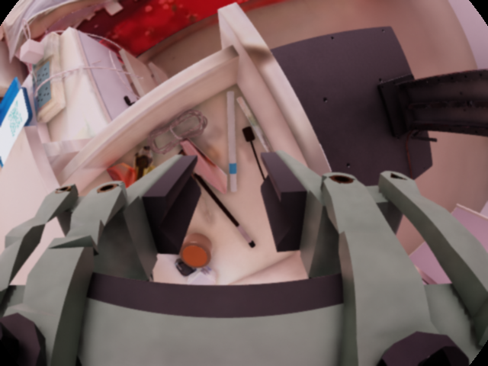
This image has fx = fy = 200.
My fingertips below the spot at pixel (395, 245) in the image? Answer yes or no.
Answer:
no
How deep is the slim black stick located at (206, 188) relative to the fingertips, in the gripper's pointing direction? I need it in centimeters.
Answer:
13.3
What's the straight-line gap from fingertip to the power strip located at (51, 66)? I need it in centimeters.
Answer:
36.1
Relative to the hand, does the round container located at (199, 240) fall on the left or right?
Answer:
left
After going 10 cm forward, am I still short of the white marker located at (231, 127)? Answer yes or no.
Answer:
yes
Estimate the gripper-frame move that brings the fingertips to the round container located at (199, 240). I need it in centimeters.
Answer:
left: 4.7, down: 12.7, forward: 10.8
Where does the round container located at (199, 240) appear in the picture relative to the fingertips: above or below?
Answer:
below
